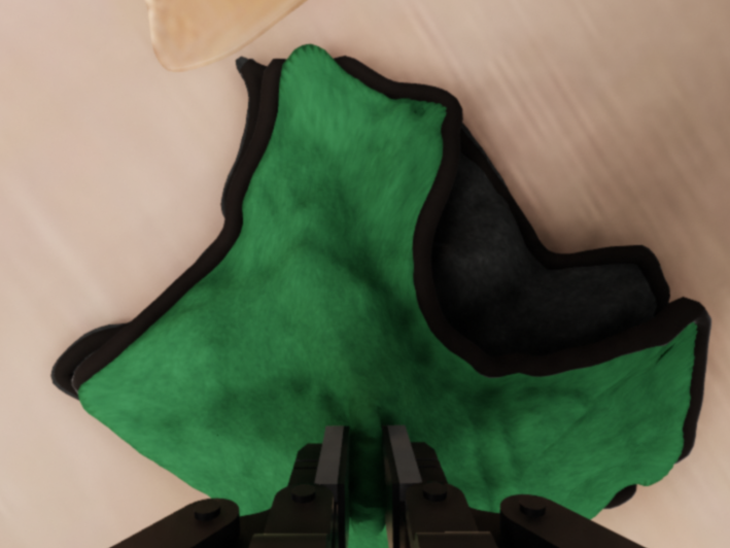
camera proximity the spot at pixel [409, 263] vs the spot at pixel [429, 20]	The spot at pixel [409, 263].
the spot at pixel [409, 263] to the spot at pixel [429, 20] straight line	9.7 centimetres.
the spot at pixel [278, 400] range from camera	17.9 centimetres.
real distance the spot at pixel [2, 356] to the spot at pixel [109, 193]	7.9 centimetres.
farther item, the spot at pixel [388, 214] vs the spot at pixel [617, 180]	The spot at pixel [617, 180].
